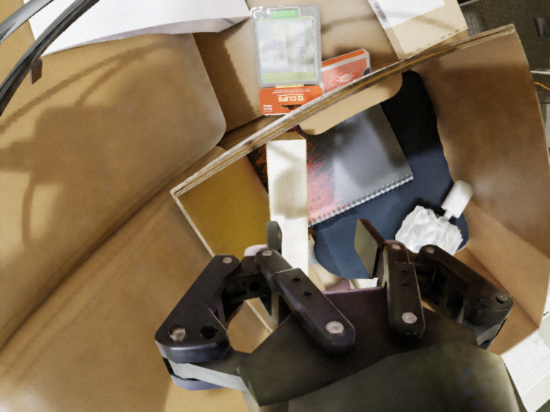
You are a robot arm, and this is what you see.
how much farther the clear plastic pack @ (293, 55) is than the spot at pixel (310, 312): 25.6 centimetres
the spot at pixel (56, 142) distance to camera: 12.0 centimetres
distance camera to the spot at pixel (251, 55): 35.6 centimetres
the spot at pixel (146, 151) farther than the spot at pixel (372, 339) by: 11.8 centimetres
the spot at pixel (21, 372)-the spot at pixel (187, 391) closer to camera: The spot at pixel (21, 372)
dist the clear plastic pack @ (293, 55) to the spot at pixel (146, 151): 25.5 centimetres
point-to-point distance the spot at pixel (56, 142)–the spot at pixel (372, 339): 18.6 centimetres
